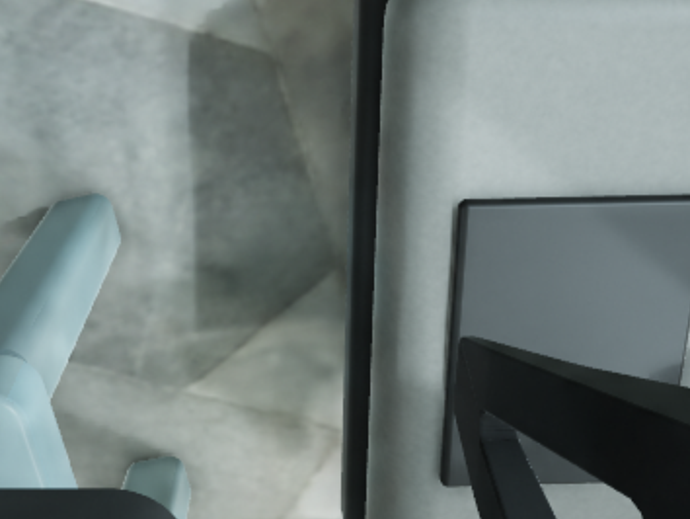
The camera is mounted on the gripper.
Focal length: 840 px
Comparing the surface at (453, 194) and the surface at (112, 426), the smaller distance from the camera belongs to the surface at (453, 194).
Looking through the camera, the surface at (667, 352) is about 56.2 cm away.
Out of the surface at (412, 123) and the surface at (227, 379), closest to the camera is the surface at (412, 123).
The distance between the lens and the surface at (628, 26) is 48.5 cm.
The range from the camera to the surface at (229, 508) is 82.4 cm.
